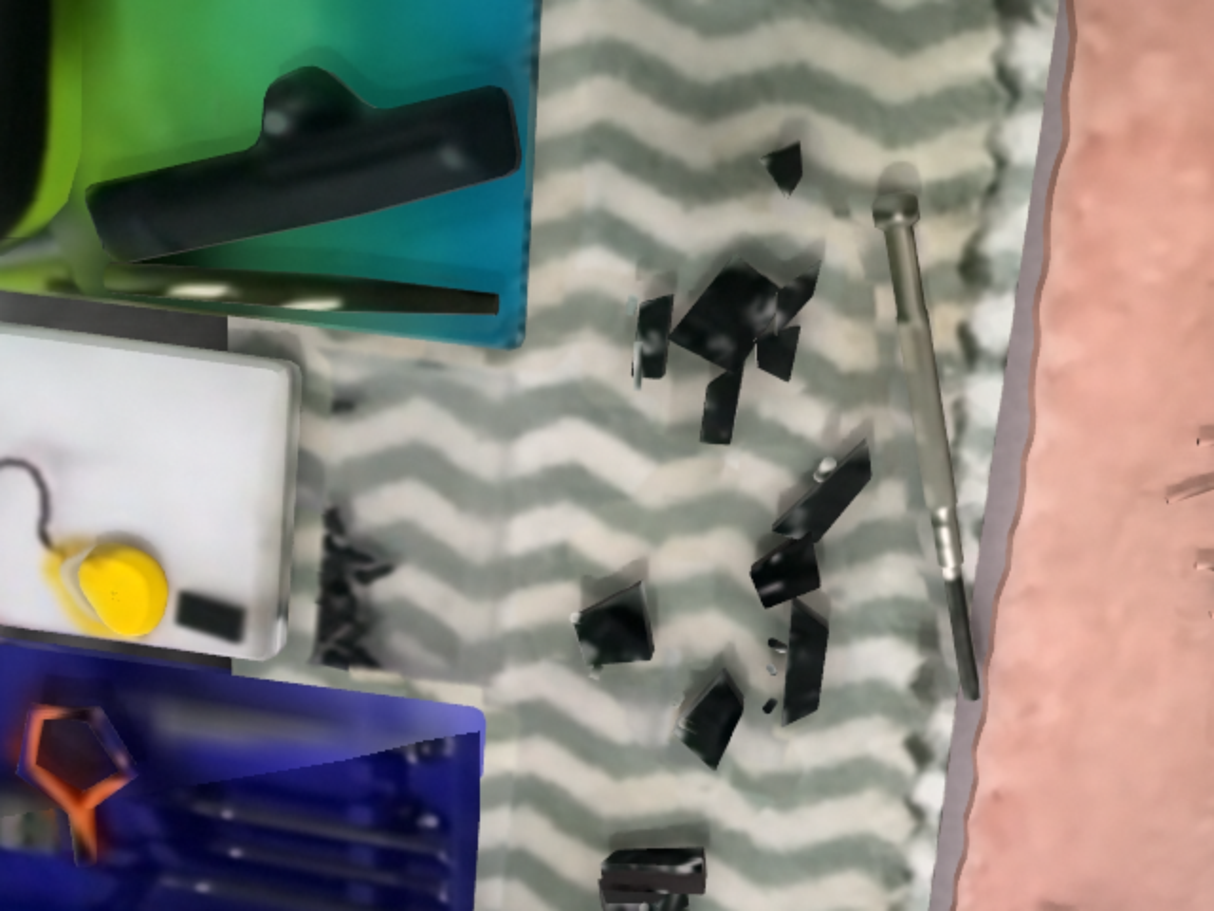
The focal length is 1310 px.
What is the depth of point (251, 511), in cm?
26.9
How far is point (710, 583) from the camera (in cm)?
26.3
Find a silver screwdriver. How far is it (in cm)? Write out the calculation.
Pixel: (905, 260)
Edges: (892, 193), (977, 700)
Size in pixels = √((977 − 892)² + (700 − 193)²) = 514 px
True size ≈ 9.8 cm
Distance = focal length × true size ÷ size in pixels = 1310 × 9.8 ÷ 514 = 25.0 cm
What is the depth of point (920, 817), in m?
0.264
